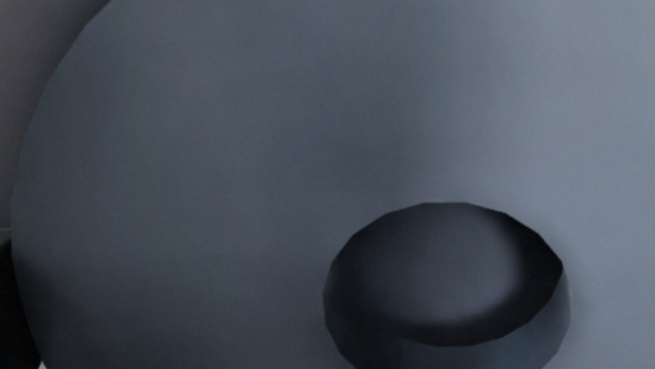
> Any idea how far the spot at (441, 333) is from the grey metal ring @ (265, 164)?
[A] 3.9 centimetres
[B] 7.2 centimetres
[A]
> So how far is the spot at (217, 367) from the spot at (130, 165)?
[A] 2.1 centimetres
[B] 4.6 centimetres
[A]
> what is distance of the grey metal ring @ (265, 164) to the camera
[A] 3.9 centimetres
[B] 11.8 centimetres
[C] 6.8 centimetres
[C]
> Tell me if the spot at (271, 191) is nearer to the camera than 4 centimetres.
[A] No
[B] Yes
[A]
> So how far away from us is the spot at (130, 165) in this picture?
[A] 14.1 centimetres
[B] 3.5 centimetres
[C] 7.0 centimetres
[C]
> Find the real distance, not the image one, between the spot at (219, 328) and the spot at (30, 285).
[A] 2.8 centimetres
[B] 1.6 centimetres
[C] 4.7 centimetres
[D] 7.9 centimetres
[B]
> Please determine whether the spot at (206, 6) is closer to the camera than the spot at (441, 333).
[A] No
[B] Yes
[B]
> From the camera, how far is the spot at (219, 328)?
[A] 2.2 centimetres
[B] 7.7 centimetres
[C] 5.1 centimetres
[D] 3.3 centimetres
[B]
